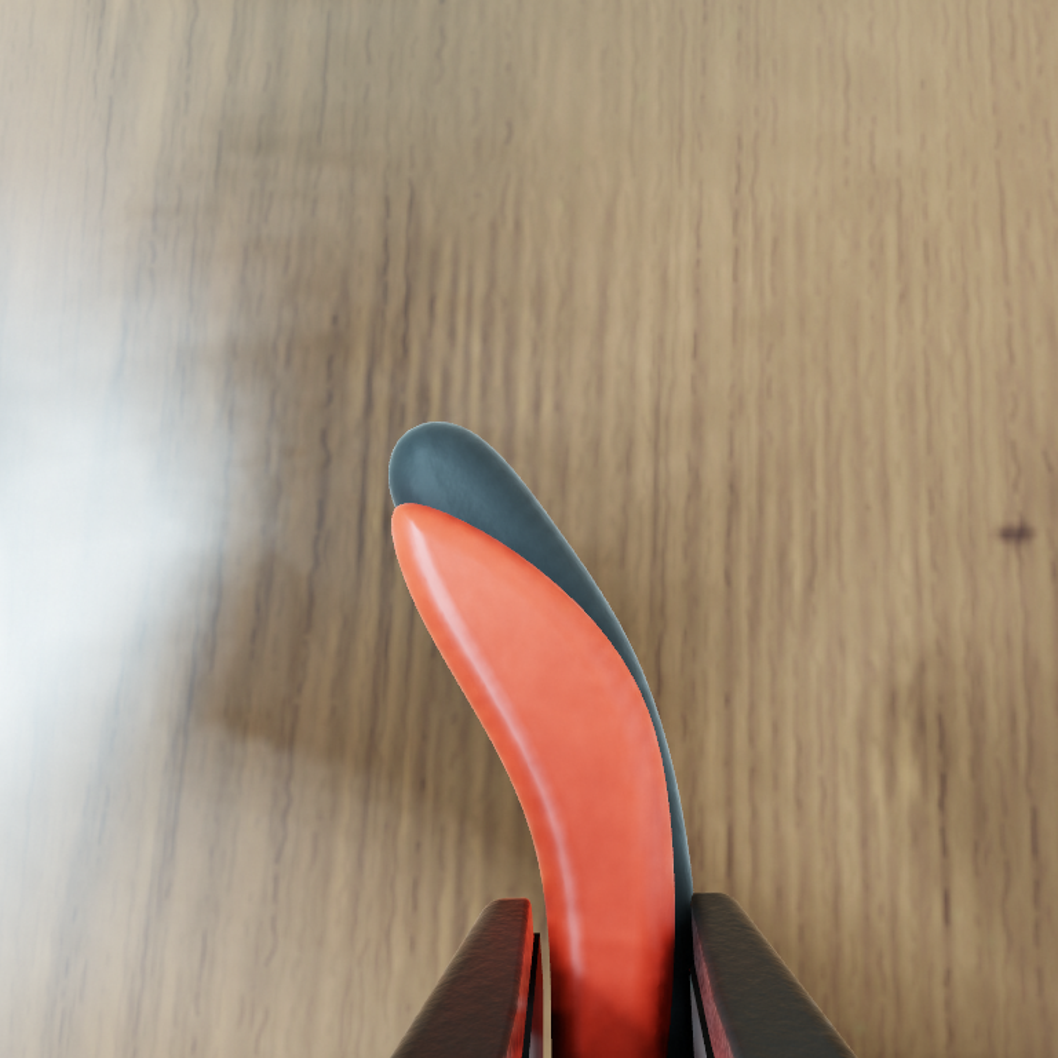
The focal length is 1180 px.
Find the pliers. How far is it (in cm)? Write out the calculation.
Position in the image: (557, 743)
Endpoints: (500, 758), (656, 710)
Span in the image = √((656 - 500)² + (758 - 710)²) = 163 px
Real span ≈ 1.2 cm
Distance from the camera = focal length · real span / span in the image = 1180 · 1.2 / 163 = 8.7 cm
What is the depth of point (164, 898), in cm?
17.6
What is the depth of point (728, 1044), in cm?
6.5
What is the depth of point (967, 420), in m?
0.172
